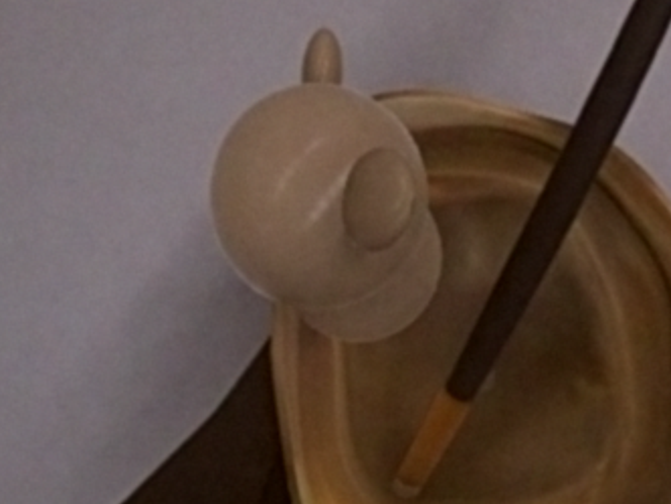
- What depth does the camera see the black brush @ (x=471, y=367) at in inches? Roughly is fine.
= 4
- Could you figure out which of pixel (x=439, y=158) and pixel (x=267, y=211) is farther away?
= pixel (x=439, y=158)
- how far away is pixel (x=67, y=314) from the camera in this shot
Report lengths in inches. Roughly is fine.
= 8
